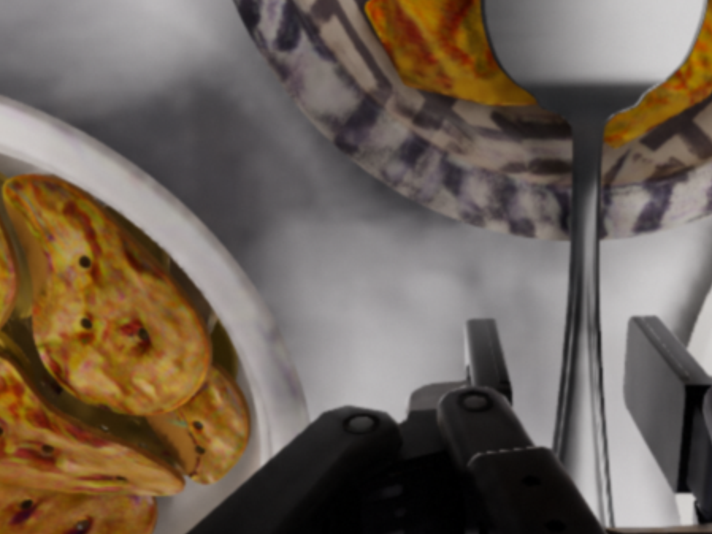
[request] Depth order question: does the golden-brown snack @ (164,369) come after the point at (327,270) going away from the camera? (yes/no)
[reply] No.
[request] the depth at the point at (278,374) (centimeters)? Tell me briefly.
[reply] Around 15.1 centimeters.
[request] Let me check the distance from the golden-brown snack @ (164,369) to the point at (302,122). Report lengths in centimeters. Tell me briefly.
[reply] 7.0 centimeters
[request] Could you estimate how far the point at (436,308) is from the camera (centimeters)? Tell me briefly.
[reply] 20.8 centimeters.
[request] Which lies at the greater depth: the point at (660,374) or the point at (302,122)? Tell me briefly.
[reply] The point at (302,122).
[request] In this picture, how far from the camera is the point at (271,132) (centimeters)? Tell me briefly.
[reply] 19.8 centimeters from the camera.
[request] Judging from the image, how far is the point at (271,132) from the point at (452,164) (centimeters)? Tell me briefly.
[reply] 6.0 centimeters or so.
